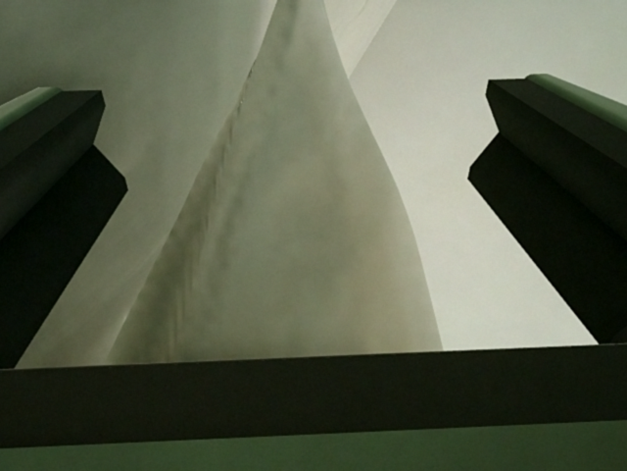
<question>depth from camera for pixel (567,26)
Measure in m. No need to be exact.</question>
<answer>about 0.44 m</answer>
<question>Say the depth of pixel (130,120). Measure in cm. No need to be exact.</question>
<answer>about 14 cm</answer>
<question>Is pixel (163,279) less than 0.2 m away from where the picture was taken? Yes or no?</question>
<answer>yes</answer>
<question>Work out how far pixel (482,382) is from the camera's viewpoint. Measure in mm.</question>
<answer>about 25 mm</answer>
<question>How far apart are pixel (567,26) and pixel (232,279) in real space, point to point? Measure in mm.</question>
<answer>about 504 mm</answer>
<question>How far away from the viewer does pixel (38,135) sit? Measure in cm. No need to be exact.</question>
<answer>about 6 cm</answer>
